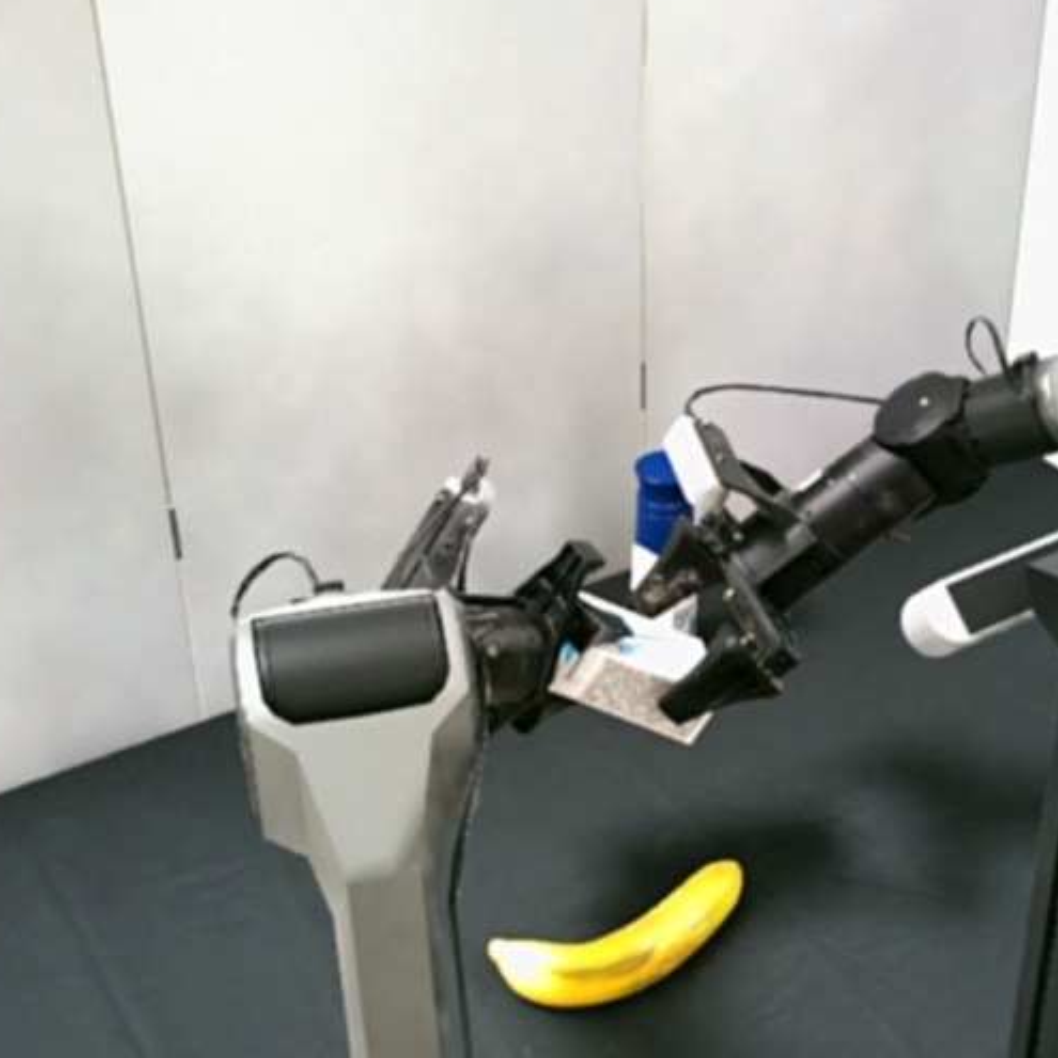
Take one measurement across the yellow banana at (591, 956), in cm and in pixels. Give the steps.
Physical size ≈ 16.0 cm
Opposite edges: (511, 985), (732, 907)
Size in pixels = √((732 - 511)² + (985 - 907)²) = 234 px
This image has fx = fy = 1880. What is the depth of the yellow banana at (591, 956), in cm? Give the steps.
Distance from the camera = focal length × physical size / size in pixels = 1880 × 16.0 / 234 = 128.5 cm
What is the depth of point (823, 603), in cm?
157.4
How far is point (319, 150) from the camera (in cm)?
129.8
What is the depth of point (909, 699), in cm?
146.4
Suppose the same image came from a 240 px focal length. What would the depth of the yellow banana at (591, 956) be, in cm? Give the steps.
Distance from the camera = focal length × physical size / size in pixels = 240 × 16.0 / 234 = 16.4 cm
